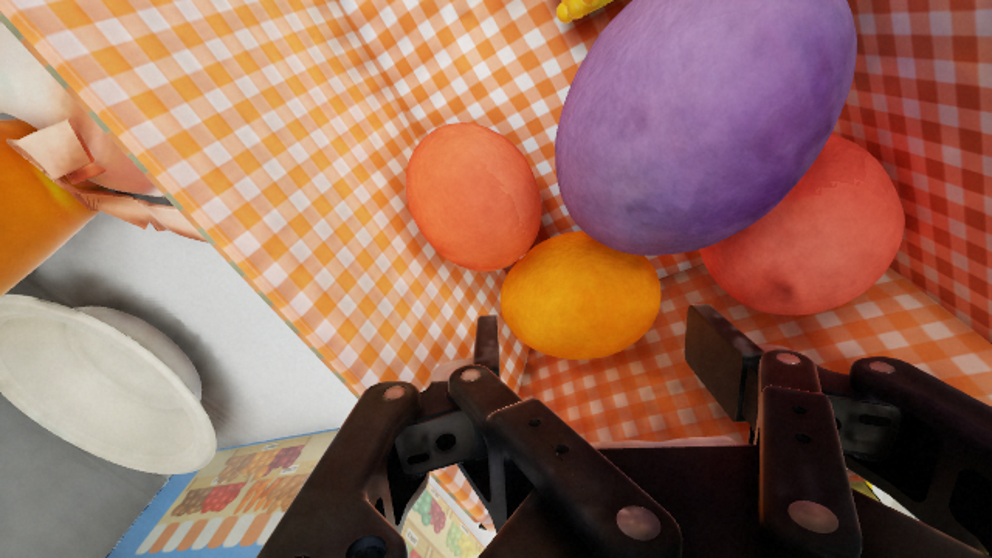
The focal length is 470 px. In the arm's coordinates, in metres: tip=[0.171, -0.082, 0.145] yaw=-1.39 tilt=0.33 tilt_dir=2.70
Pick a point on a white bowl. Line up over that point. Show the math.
White bowl: at (101, 386)
Where the gripper would land: (591, 258)
Gap right in the image ≈ -0.339 m
Gap up in the image ≈ -0.133 m
Image right, in the arm's axes = (cos(yaw), sin(yaw)) = (cos(-1.39), sin(-1.39)) = (0.180, -0.984)
Image up, in the arm's axes = (-sin(yaw), cos(yaw)) = (0.984, 0.180)
Move = gap right * image right + gap up * image up = -0.339 * (0.180, -0.984) + (-0.133) * (0.984, 0.180) = (-0.192, 0.310) m
New position = tip + move = (0.171, -0.082) + (-0.192, 0.310) = (-0.021, 0.228) m
Length of the move = sqrt((-0.192)^2 + 0.310^2) = 0.365 m
Lined up to begin with (within 0.02 m)? 0.365 >= 0.02, so no
